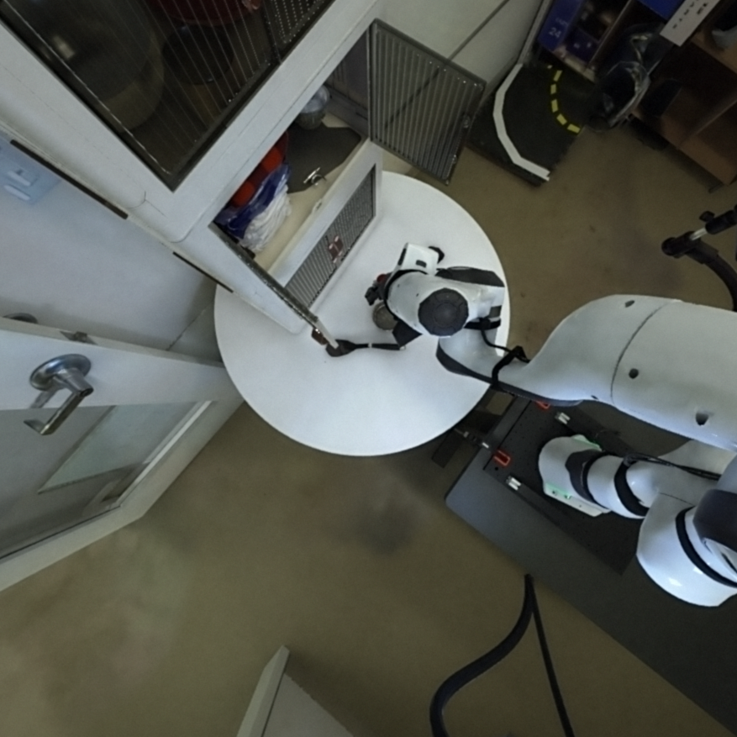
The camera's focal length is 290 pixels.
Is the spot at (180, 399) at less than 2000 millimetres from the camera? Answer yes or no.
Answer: yes
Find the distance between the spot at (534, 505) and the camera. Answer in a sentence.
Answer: I'd say 785 millimetres.
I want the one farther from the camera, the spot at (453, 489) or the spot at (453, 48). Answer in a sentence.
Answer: The spot at (453, 48) is the more distant one.
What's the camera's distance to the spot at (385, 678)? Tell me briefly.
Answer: Roughly 1466 millimetres from the viewpoint.
